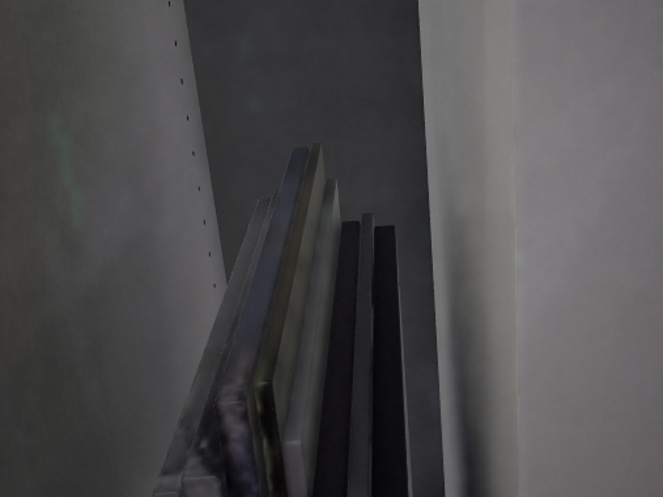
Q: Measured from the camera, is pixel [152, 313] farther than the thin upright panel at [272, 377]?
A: yes
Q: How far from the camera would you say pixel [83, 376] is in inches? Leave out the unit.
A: 18.9
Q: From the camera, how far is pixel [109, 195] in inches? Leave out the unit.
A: 21.4
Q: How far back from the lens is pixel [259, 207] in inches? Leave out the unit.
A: 22.8
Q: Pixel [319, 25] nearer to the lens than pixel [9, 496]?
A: no
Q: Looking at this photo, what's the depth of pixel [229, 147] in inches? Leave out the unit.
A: 32.3
